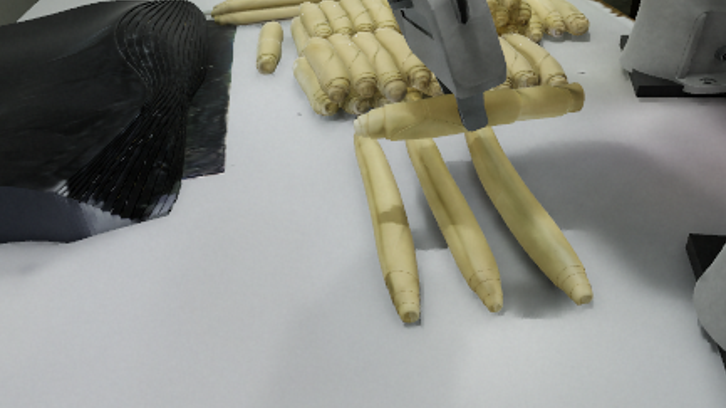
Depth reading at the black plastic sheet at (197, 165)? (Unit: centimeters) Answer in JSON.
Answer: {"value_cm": 71.2}
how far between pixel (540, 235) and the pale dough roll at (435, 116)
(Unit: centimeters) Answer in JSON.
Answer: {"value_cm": 13.2}
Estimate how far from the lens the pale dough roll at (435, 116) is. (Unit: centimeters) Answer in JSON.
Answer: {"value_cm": 50.3}
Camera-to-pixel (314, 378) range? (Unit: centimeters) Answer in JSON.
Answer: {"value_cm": 44.7}
